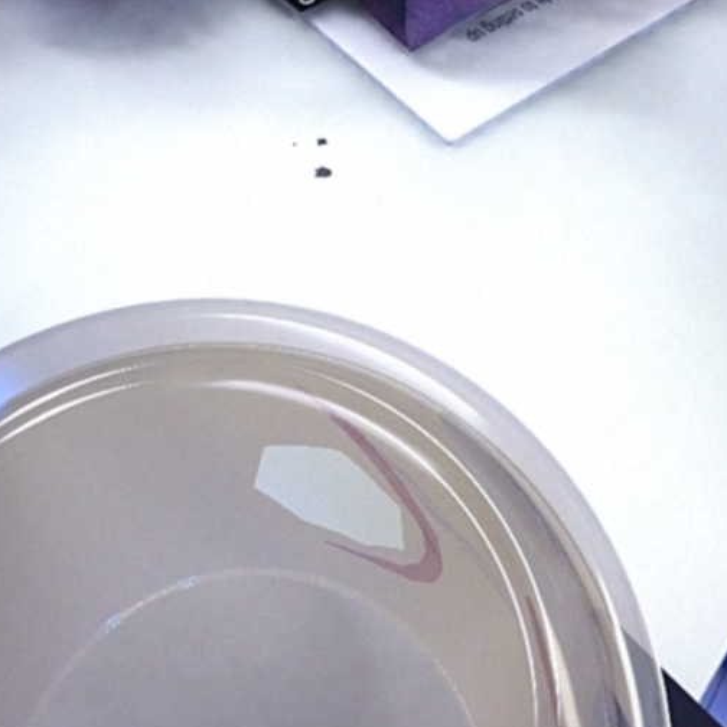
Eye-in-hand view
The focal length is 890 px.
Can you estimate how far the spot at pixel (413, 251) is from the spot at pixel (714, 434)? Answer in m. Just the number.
0.087
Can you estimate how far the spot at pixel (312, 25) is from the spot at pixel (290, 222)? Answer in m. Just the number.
0.079
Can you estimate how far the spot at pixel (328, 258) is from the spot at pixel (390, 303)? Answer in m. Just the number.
0.022
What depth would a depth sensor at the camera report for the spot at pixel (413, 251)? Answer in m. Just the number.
0.242
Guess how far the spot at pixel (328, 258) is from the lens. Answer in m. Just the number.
0.239
